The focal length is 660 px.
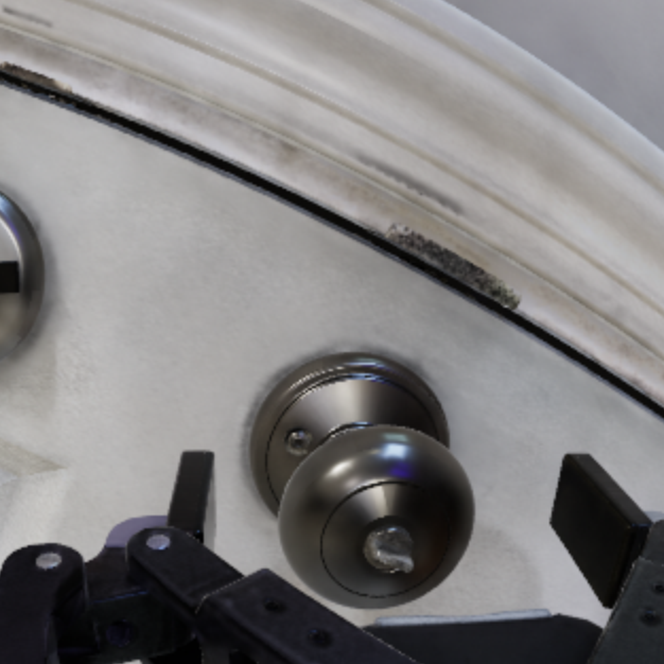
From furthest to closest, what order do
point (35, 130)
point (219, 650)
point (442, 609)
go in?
1. point (442, 609)
2. point (35, 130)
3. point (219, 650)

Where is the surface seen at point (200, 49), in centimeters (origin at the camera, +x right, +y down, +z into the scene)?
(-3.4, -7.8, 16.7)

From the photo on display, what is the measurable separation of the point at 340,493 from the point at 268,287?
0.073 m

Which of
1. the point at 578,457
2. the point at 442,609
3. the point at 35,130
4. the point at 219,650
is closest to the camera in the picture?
the point at 219,650

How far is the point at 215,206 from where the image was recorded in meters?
0.194

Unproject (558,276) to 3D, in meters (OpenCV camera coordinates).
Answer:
(0.069, -0.018, 0.194)

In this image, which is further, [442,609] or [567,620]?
[442,609]

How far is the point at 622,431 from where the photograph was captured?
22.8cm

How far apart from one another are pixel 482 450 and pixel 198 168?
13.1cm

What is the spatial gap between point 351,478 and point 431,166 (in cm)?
8.9

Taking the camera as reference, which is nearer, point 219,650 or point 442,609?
point 219,650

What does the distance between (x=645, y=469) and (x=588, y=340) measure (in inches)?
2.44

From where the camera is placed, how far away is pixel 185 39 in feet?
0.542

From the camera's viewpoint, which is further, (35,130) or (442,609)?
(442,609)

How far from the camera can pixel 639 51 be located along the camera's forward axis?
0.193m

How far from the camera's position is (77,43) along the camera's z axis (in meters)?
0.163

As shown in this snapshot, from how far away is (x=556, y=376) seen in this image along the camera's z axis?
0.220 m

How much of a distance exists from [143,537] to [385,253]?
124 millimetres

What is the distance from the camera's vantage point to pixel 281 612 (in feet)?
0.275

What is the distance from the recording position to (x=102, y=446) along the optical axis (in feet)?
0.670

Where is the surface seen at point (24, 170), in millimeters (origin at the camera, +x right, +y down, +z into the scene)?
(-91, -52, 183)

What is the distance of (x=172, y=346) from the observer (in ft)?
0.659

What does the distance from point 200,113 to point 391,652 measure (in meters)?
0.157
